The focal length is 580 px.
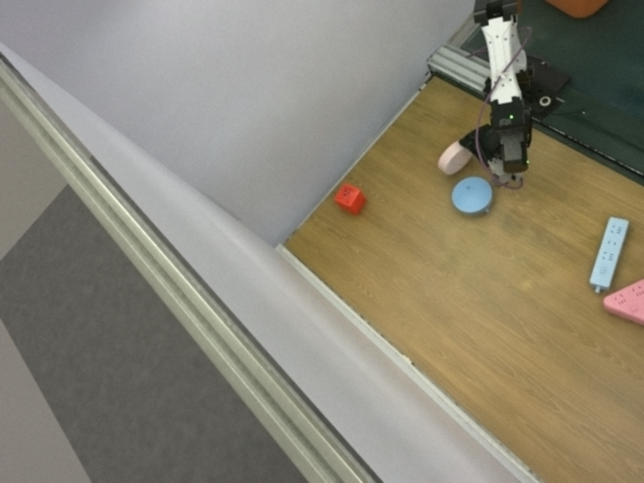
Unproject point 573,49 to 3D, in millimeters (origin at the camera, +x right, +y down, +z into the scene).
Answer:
(705, -536, 1631)

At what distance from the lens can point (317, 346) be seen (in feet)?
2.44

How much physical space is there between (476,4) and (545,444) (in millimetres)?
984

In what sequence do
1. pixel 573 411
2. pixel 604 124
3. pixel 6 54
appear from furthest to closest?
1. pixel 604 124
2. pixel 573 411
3. pixel 6 54

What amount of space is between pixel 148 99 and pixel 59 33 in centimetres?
22.9

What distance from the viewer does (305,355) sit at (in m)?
0.63

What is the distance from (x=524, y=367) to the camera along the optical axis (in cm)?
137.8

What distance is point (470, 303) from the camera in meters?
1.49

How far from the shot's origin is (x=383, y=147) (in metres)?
1.78

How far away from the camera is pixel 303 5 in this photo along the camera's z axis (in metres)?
1.38

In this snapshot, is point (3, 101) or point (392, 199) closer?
point (3, 101)

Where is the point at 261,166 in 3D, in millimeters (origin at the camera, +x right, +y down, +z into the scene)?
(-164, -203, 1578)

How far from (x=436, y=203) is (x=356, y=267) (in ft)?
0.94

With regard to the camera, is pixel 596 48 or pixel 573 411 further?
pixel 596 48

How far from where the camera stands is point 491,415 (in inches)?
53.88

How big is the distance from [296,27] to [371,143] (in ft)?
1.71

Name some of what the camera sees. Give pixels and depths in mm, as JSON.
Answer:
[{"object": "light blue long power strip", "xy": [611, 240], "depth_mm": 1376}, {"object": "blue round socket", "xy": [464, 195], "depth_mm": 1568}, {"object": "red cube socket", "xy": [345, 199], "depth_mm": 1686}, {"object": "pink round socket", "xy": [449, 158], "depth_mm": 1549}]

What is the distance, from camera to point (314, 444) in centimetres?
42.4
